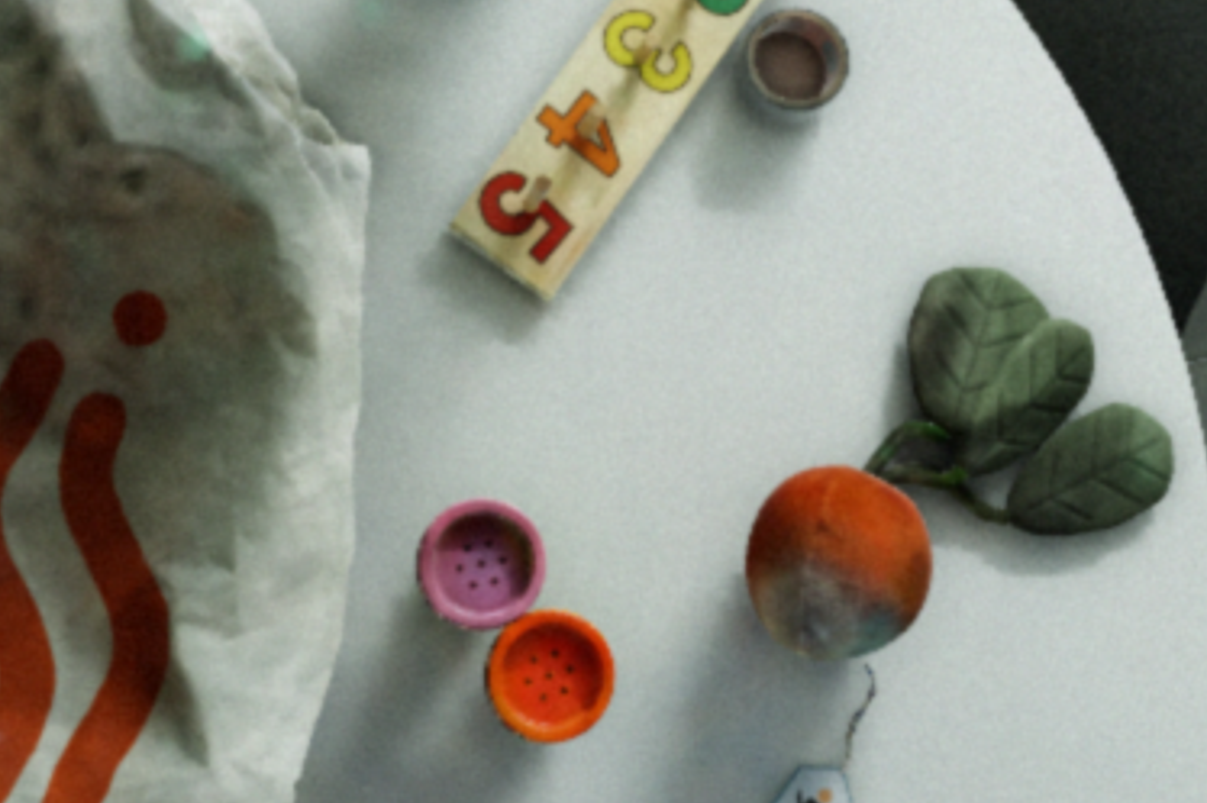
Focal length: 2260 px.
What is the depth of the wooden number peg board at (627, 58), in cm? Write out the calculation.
True size ≈ 5.3 cm
Opposite edges: (590, 32), (689, 103)
Apparent size = √((689 - 590)² + (103 - 32)²) = 122 px
Distance = focal length × true size / apparent size = 2260 × 5.3 / 122 = 98.2 cm
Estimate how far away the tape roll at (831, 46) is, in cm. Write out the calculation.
True size ≈ 5.1 cm
Opposite edges: (748, 107), (832, 24)
Apparent size = √((832 - 748)² + (107 - 24)²) = 118 px
Distance = focal length × true size / apparent size = 2260 × 5.1 / 118 = 97.7 cm
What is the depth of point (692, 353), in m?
0.97
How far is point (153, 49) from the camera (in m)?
0.86
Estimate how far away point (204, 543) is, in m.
0.84
